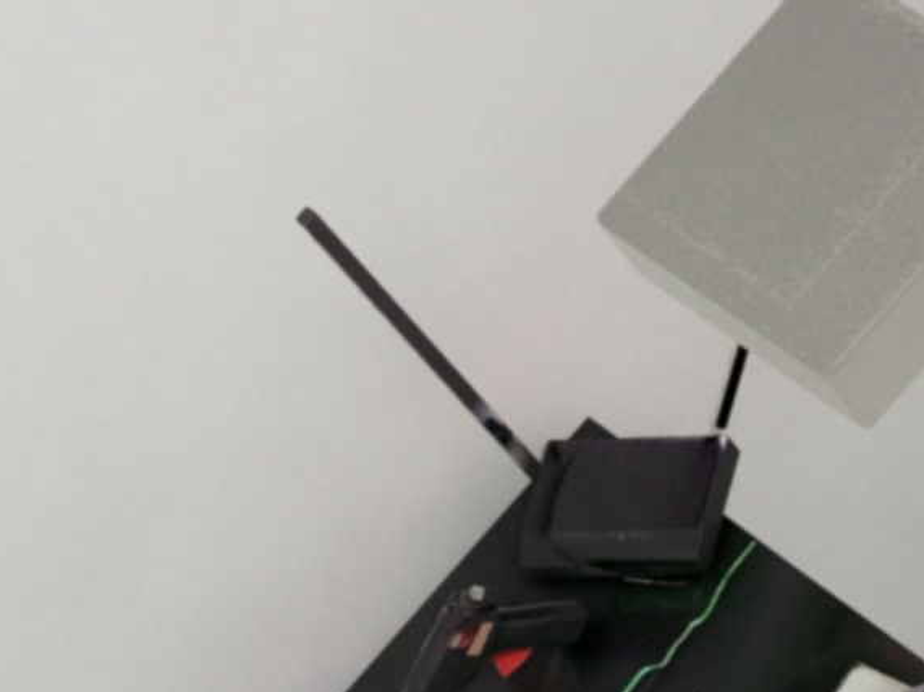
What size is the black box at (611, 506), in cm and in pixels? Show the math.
Real span ≈ 17.5 cm
Opposite edges: (527, 508), (726, 504)
Span in the image = √((726 - 527)² + (508 - 504)²) = 199 px
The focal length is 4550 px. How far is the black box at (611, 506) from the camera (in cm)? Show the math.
Depth = focal length × real span / span in the image = 4550 × 17.5 / 199 = 400.1 cm
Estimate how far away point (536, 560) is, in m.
3.85
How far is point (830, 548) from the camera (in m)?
4.28
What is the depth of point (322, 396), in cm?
372.9
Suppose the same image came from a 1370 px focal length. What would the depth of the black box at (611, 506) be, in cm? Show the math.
Depth = focal length × real span / span in the image = 1370 × 17.5 / 199 = 120.5 cm
